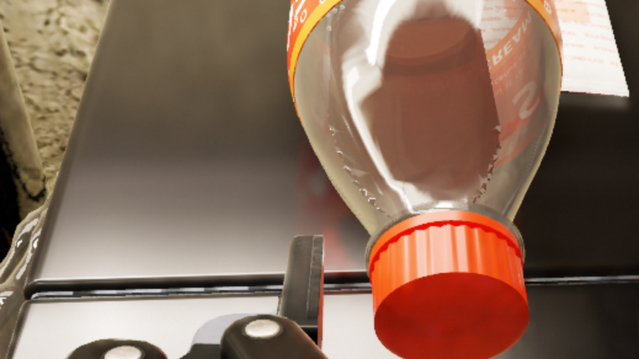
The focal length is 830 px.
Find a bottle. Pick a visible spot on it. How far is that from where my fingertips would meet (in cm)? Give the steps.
Where the fingertips would meet: pixel (479, 267), depth ≈ 16.9 cm
Bottle: pixel (437, 79), depth ≈ 17.8 cm
Ahead = object depth - fingertip depth = 17.8 - 16.9 = 0.9 cm
Right of the fingertips ≈ -0.8 cm
Down from the fingertips ≈ -3.9 cm
Straight-line distance = sqrt(ahead^2 + right^2 + down^2) = sqrt(0.9^2 + (-0.8)^2 + (-3.9)^2) = 4.1 cm
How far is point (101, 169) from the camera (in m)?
0.246
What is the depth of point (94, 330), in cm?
20.5
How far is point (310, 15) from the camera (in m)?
0.204
